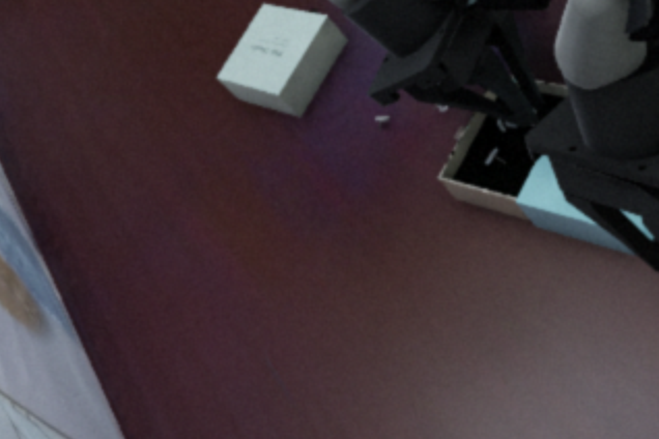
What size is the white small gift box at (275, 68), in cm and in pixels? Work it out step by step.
Actual size: about 9.8 cm
Edge pixels: (255, 103), (312, 8)
Apparent size = sqrt((312 - 255)^2 + (103 - 8)^2) = 111 px
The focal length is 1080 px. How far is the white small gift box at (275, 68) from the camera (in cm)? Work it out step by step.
Distance from the camera = focal length * actual size / apparent size = 1080 * 9.8 / 111 = 95.4 cm
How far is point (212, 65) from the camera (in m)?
1.004
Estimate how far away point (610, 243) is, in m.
0.664
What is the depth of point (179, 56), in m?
1.041
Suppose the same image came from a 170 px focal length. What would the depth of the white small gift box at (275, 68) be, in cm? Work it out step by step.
Distance from the camera = focal length * actual size / apparent size = 170 * 9.8 / 111 = 15.0 cm
